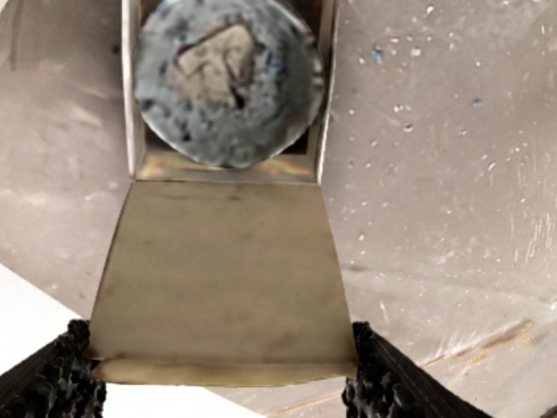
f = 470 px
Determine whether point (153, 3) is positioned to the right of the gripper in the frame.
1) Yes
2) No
2
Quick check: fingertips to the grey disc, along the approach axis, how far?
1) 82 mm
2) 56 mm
2
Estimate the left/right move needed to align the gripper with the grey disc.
Left by 10 mm.
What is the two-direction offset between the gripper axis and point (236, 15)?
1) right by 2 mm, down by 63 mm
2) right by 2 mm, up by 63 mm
2
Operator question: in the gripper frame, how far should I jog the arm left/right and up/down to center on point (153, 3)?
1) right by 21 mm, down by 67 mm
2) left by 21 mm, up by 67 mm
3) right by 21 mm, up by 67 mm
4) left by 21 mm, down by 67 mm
2
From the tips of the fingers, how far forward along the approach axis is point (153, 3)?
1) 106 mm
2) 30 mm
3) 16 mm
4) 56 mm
4
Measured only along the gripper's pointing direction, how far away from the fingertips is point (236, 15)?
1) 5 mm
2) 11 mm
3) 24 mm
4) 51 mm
4
